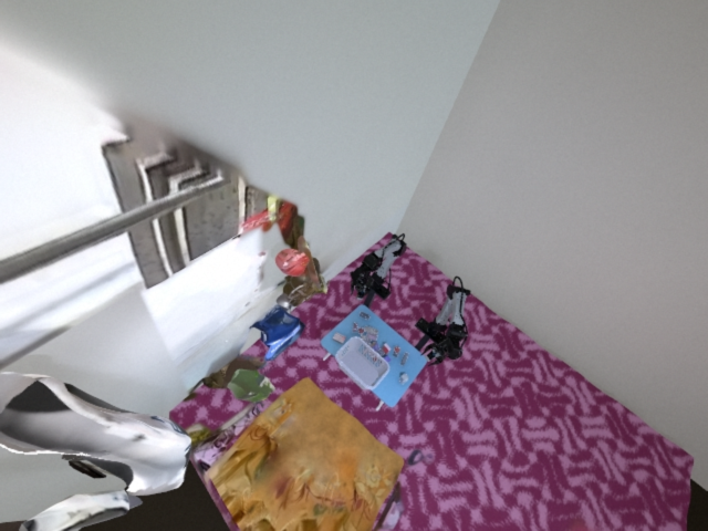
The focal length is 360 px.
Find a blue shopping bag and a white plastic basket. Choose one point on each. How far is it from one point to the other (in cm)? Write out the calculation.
Blue shopping bag: at (273, 336), depth ≈ 219.3 cm
White plastic basket: at (351, 365), depth ≈ 211.2 cm
Offset in the image plane ≈ 50.2 cm
Depth offset = 219.3 - 211.2 = 8.1 cm
Total distance = √(offset in the image plane² + depth offset²) = √(50.2² + 8.1²) = 50.8 cm
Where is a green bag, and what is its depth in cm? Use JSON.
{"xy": [242, 389], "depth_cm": 187.2}
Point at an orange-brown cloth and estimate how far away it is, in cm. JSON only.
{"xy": [284, 447], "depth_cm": 197.0}
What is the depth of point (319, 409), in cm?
214.7
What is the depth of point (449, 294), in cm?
197.9
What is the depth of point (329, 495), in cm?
189.6
